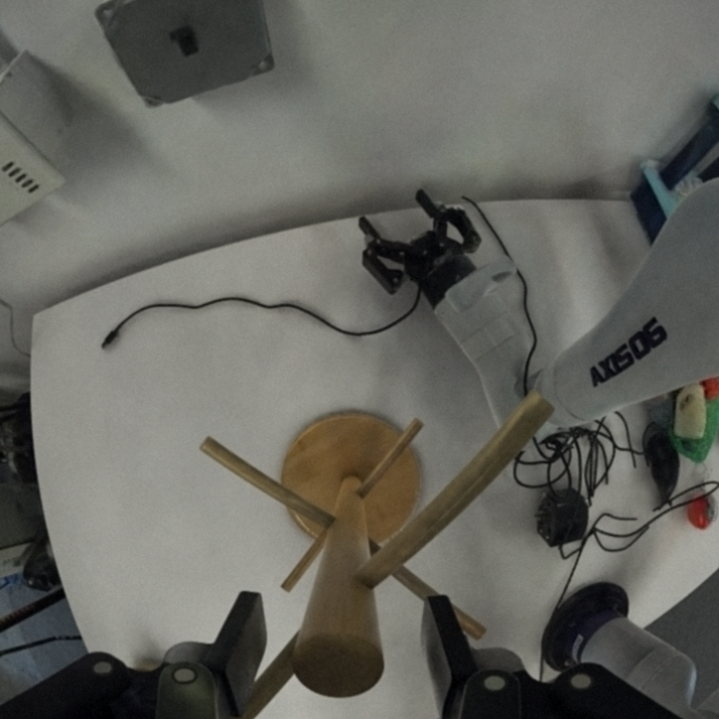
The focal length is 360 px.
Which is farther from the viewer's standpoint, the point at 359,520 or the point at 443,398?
the point at 443,398

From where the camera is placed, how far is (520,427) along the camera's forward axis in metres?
0.085

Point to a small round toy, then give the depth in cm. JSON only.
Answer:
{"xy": [697, 507], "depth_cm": 35.1}

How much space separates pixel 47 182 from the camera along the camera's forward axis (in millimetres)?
182

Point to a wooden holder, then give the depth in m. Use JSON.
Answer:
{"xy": [335, 491], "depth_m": 0.386}

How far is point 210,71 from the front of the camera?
0.573 feet

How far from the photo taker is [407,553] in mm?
95

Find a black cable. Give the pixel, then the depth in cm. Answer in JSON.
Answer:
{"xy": [106, 340], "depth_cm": 42.6}

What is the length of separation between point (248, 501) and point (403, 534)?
0.355 meters

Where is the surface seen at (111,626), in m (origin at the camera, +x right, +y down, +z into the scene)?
(-0.386, 0.412, 0.344)

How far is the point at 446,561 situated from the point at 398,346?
0.278 m

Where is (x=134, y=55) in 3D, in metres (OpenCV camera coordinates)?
(-0.146, -0.200, 0.137)

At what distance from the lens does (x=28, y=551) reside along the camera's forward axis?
63.1 cm

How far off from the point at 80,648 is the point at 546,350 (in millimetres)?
2130

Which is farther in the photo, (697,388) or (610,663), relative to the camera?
(697,388)

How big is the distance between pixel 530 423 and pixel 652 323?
115 millimetres

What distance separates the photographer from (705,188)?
0.272 ft

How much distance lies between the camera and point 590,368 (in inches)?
8.23

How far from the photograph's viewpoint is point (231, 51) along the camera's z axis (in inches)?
6.43
